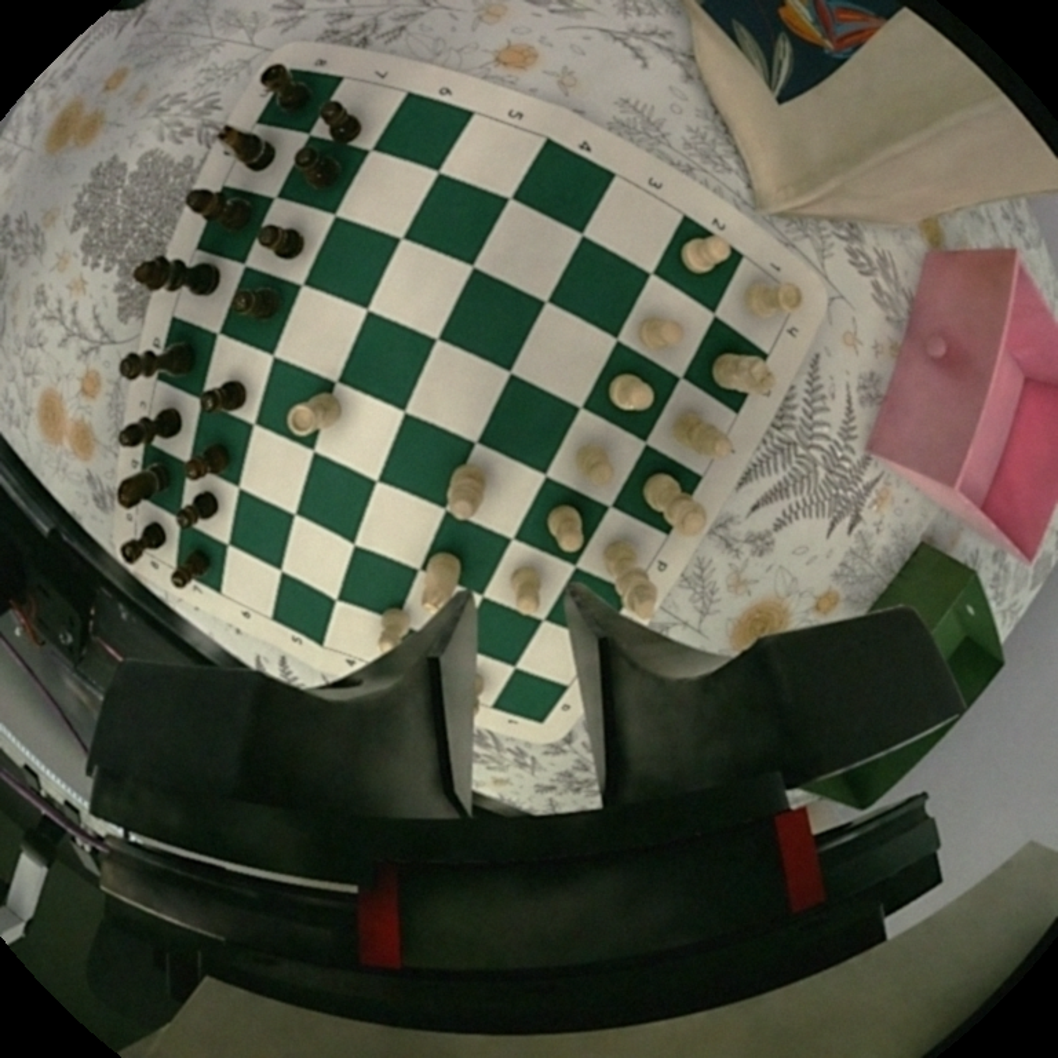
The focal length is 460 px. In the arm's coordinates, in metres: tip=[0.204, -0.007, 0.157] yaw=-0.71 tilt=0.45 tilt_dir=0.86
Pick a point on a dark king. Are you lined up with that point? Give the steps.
Dark king: at (210, 281)
Spot straight below the gripper: (510, 493)
Offset right in the image ~ -0.140 m
Offset up in the image ~ 0.128 m
Image right, in the arm's axes = (cos(yaw), sin(yaw)) = (cos(-0.71), sin(-0.71)) = (0.758, -0.652)
Image up, in the arm's axes = (-sin(yaw), cos(yaw)) = (0.652, 0.758)
Move = offset right * image right + offset up * image up = -0.140 * (0.758, -0.652) + 0.128 * (0.652, 0.758) = (-0.023, 0.188) m
Target = tip + move = (0.204, -0.007) + (-0.023, 0.188) = (0.181, 0.181) m
Distance to move = sqrt((-0.023)**2 + 0.188**2) = 0.189 m
Lined up (within 0.02 m)? 0.189 >= 0.02, so no
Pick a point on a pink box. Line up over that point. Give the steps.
Pink box: at (974, 397)
Spot straight below the gripper: (510, 493)
Offset right in the image ~ 0.236 m
Offset up in the image ~ 0.061 m
Image right, in the arm's axes = (cos(yaw), sin(yaw)) = (cos(-0.71), sin(-0.71)) = (0.758, -0.652)
Image up, in the arm's axes = (-sin(yaw), cos(yaw)) = (0.652, 0.758)
Move = offset right * image right + offset up * image up = 0.236 * (0.758, -0.652) + 0.061 * (0.652, 0.758) = (0.219, -0.108) m
Target = tip + move = (0.204, -0.007) + (0.219, -0.108) = (0.423, -0.115) m
Distance to move = sqrt(0.219**2 + (-0.108)**2) = 0.244 m
Already lined up (within 0.02 m)? 0.244 >= 0.02, so no
